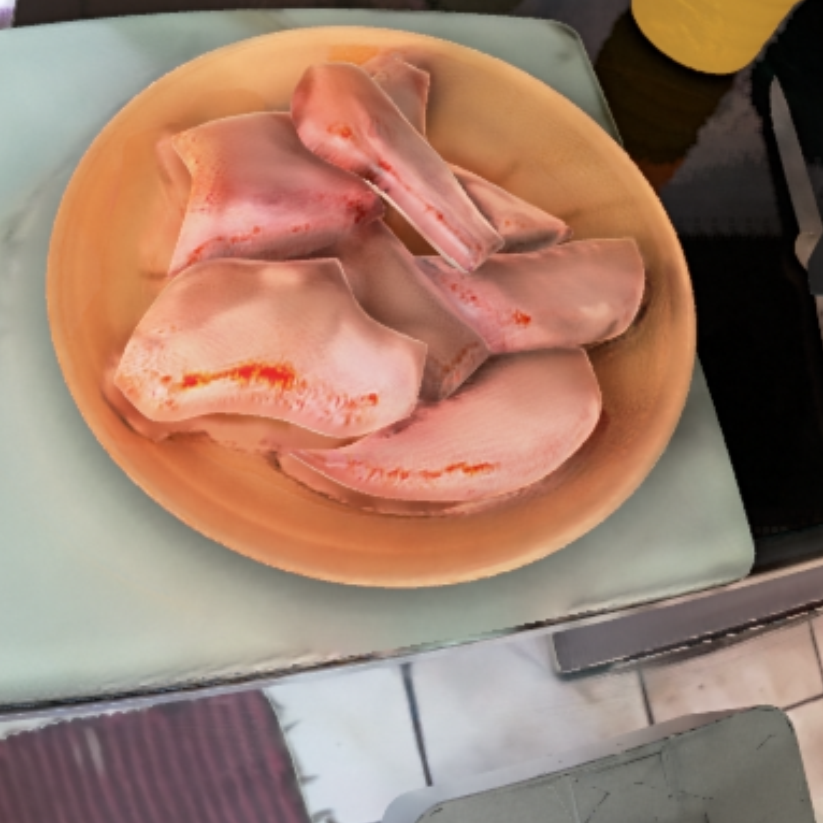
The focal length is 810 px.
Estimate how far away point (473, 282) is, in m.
0.221
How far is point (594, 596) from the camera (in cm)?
23.1
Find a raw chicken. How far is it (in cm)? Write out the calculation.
Position in the image: (319, 362)
Edges: (135, 329), (424, 356)
Size in pixels = sqrt((424 - 135)**2 + (356 - 329)**2) = 290 px
Physical size ~ 7.4 cm
Distance from the camera = focal length * physical size / size in pixels = 810 * 7.4 / 290 = 20.7 cm
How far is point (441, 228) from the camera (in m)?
0.217
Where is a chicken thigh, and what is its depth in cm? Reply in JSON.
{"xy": [261, 185], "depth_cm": 21.2}
